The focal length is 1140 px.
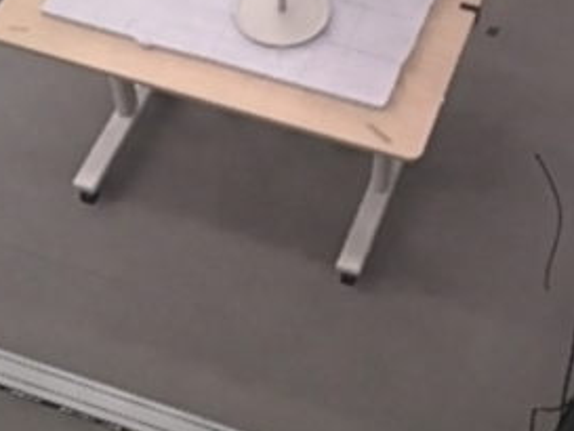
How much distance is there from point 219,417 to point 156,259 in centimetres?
46.2

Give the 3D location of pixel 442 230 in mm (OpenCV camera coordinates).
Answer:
(403, 38, 2931)

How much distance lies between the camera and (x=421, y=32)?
2.469 meters

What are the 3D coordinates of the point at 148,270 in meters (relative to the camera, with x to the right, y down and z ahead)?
(-0.345, 0.136, 2.870)

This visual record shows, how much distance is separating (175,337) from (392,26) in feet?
2.999

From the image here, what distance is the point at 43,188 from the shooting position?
301.3 cm

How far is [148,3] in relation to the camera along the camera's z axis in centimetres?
249.5

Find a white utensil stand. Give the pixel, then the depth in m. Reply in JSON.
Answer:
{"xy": [270, 3], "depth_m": 2.478}

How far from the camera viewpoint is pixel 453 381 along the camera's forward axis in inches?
105.94

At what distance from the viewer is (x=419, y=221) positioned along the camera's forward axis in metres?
2.946

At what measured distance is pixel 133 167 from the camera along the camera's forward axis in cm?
305.0

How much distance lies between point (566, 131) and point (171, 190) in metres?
1.093

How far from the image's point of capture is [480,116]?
314.2cm

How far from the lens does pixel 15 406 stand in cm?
266.7
